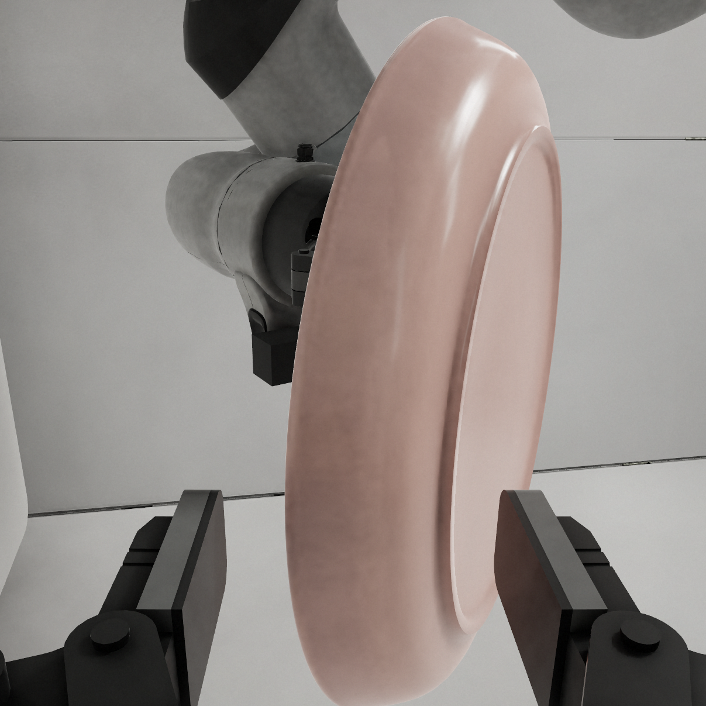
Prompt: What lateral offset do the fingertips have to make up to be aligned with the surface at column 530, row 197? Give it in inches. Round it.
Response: right 2 in

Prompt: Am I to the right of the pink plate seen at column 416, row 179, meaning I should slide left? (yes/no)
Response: no

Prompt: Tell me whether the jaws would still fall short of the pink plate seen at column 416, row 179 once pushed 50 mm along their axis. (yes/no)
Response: no

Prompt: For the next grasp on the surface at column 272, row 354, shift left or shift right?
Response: left

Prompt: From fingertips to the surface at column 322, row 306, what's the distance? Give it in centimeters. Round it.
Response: 5 cm

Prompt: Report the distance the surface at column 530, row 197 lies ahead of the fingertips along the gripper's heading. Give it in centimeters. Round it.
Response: 9 cm

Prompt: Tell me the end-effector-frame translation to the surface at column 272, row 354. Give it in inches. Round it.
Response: left 2 in; down 2 in; forward 11 in

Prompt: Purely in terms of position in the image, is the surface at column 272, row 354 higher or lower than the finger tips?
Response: higher

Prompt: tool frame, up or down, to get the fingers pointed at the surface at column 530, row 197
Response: up

